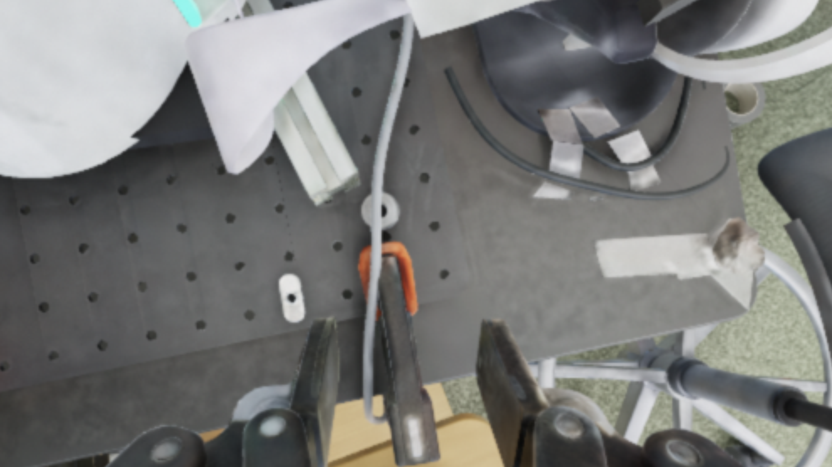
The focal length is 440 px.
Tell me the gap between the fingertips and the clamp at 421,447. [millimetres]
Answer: About 82 millimeters.
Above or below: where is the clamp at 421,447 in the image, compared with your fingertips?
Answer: Below.
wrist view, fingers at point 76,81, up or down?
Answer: Up.
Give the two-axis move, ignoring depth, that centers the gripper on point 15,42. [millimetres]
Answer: 121 millimeters left, 79 millimeters up.
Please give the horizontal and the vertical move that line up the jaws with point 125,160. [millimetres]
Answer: 139 millimeters left, 27 millimeters up.
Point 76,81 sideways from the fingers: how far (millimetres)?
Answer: 118 millimeters left.
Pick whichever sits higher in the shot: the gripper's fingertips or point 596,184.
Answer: Point 596,184.
